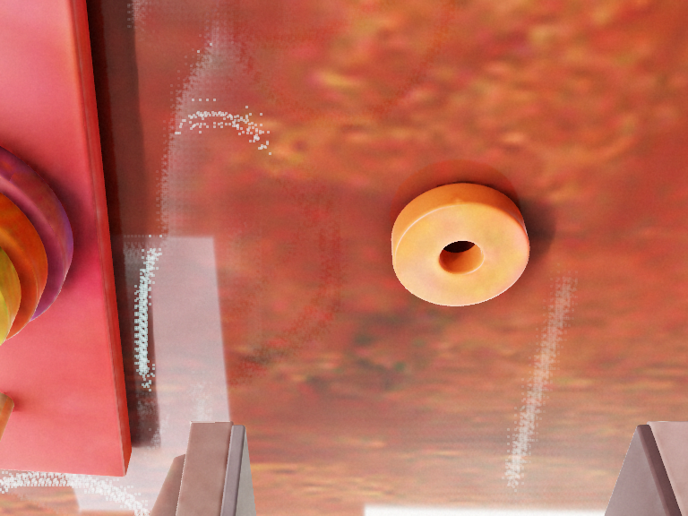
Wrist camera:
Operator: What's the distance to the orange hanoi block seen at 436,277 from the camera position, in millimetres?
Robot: 187 mm
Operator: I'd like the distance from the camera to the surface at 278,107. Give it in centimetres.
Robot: 16.8 cm
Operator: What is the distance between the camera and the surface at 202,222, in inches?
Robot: 7.4 in
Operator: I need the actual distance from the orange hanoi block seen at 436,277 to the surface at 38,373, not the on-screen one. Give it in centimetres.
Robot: 10.2 cm
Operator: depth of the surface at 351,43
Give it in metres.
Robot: 0.159 m
